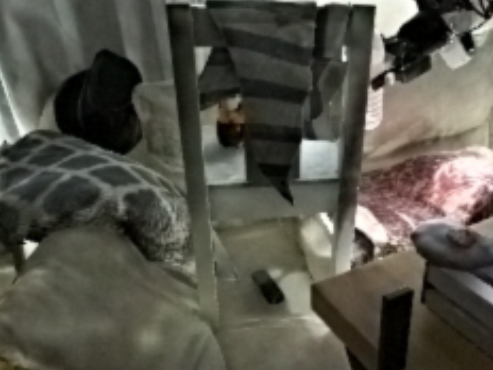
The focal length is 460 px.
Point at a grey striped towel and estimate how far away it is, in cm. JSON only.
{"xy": [277, 71], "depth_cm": 57.6}
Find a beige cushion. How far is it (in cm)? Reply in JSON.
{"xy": [137, 349], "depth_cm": 59.4}
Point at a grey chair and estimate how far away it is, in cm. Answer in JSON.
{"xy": [313, 190], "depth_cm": 71.7}
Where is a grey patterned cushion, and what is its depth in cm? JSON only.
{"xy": [49, 181], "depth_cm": 74.2}
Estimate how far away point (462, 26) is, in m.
0.827
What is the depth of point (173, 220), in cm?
81.6
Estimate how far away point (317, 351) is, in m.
0.717
